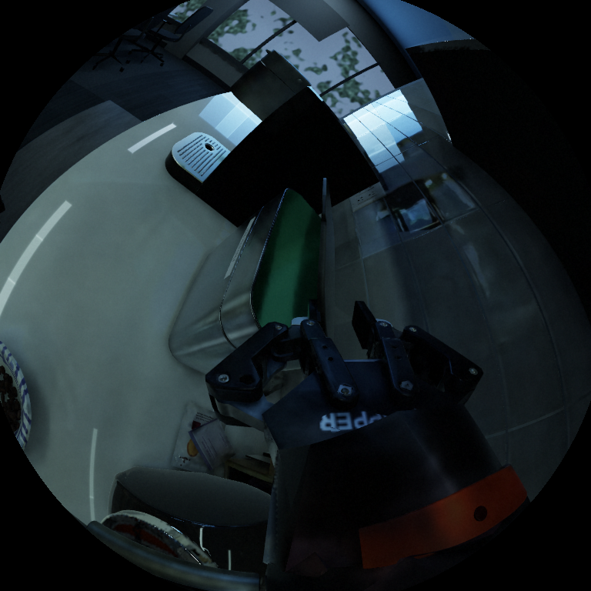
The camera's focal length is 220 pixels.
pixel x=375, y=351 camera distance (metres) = 0.111
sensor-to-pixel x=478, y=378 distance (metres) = 0.074
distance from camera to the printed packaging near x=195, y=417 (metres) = 0.273
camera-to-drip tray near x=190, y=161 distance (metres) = 0.374
